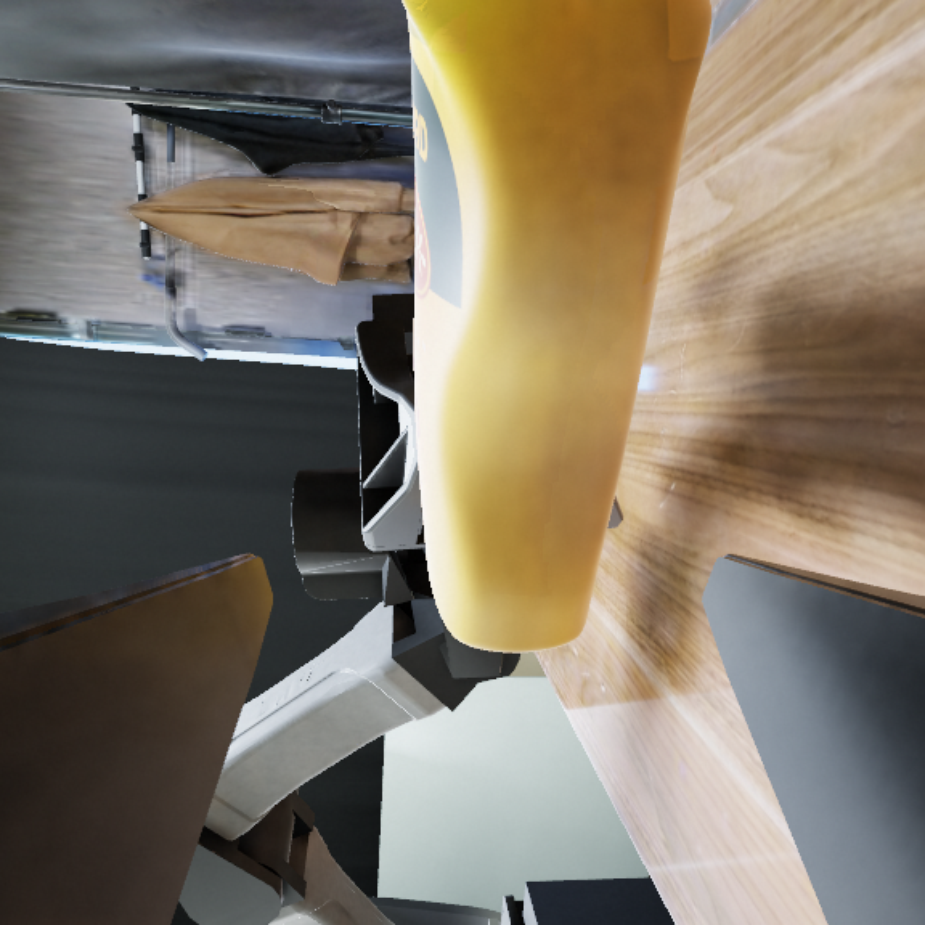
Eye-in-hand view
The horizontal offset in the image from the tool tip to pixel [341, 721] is 8 cm to the left.
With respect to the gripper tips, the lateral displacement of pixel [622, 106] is 2 cm to the right.
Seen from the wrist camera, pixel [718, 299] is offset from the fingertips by 12 cm to the right.
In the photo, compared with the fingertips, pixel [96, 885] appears lower.
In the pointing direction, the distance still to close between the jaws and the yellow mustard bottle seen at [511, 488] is 4 cm.
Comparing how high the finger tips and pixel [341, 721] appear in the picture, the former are higher.
